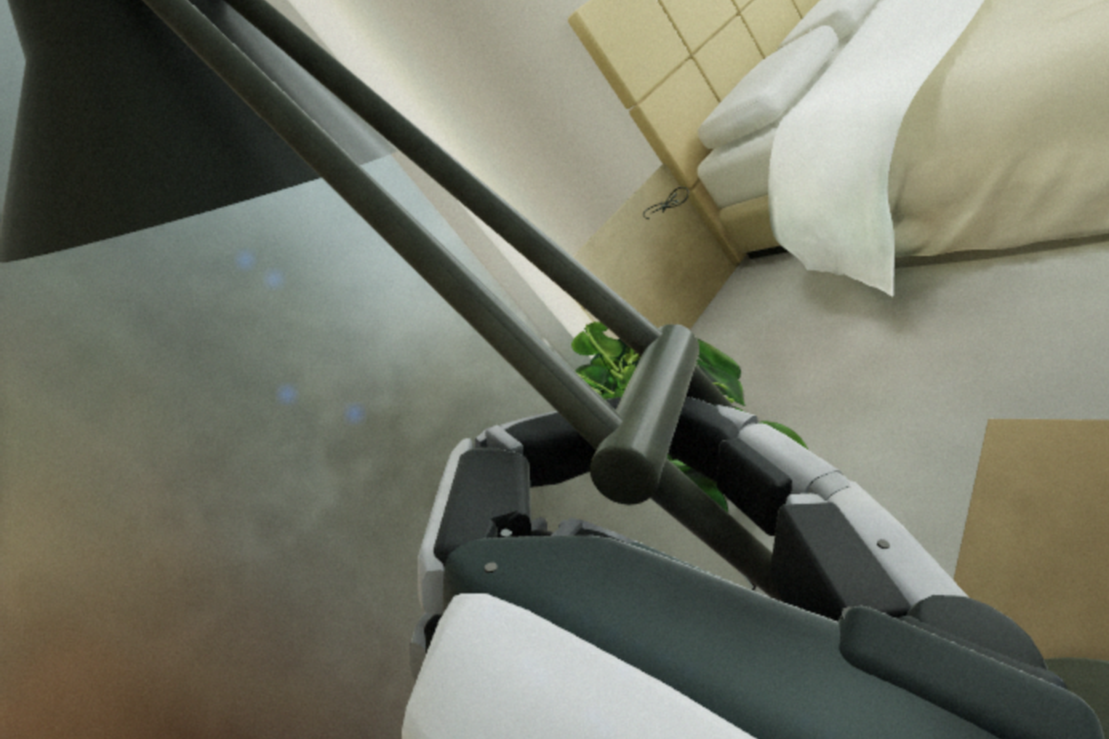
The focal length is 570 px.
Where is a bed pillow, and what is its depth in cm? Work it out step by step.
Location: (743, 109)
Opposite edges: (710, 148), (831, 27)
Apparent size = √((831 − 710)² + (148 − 27)²) = 171 px
True size ≈ 63.9 cm
Distance from the camera = focal length × true size / apparent size = 570 × 63.9 / 171 = 213.0 cm
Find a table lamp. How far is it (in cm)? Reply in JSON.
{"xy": [132, 27], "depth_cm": 18.7}
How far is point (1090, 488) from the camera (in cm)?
48.9
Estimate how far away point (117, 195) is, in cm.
17.7
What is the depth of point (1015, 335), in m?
1.253
